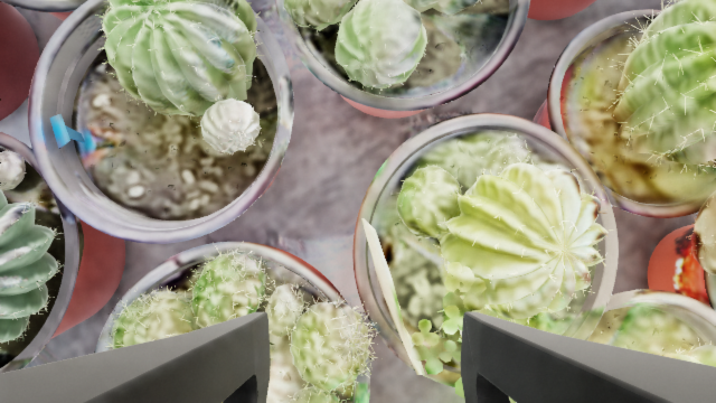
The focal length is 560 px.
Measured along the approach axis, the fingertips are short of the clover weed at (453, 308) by 2.7 in.
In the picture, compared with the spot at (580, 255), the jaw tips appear lower.
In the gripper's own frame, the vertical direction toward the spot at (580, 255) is down.
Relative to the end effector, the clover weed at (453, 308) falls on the right.
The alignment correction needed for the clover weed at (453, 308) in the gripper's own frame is 1.2 in right and 1.1 in down.
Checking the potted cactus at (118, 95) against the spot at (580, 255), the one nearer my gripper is the spot at (580, 255).
